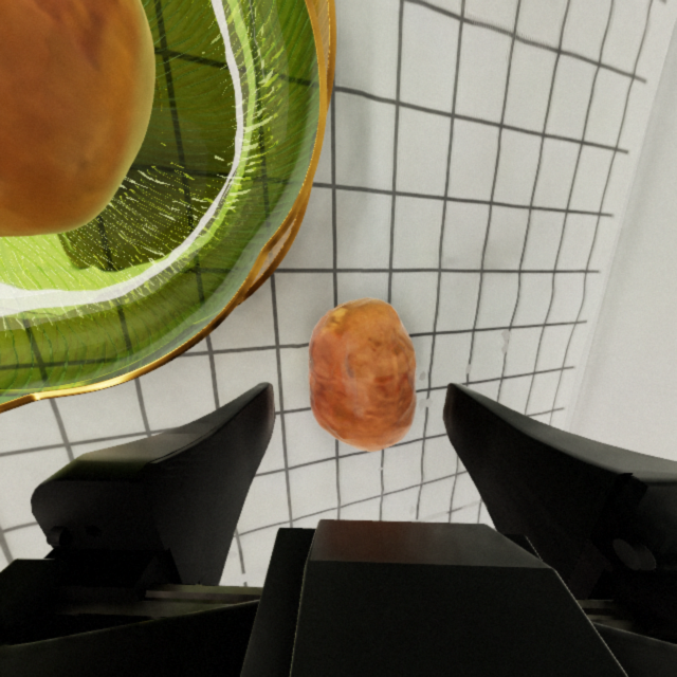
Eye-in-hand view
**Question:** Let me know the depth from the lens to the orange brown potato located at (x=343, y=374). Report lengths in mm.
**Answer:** ~107 millimeters

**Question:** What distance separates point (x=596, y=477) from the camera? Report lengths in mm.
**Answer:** ~46 millimeters

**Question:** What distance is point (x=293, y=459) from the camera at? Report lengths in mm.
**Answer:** ~170 millimeters

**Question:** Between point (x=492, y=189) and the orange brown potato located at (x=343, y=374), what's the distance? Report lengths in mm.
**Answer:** ~174 millimeters

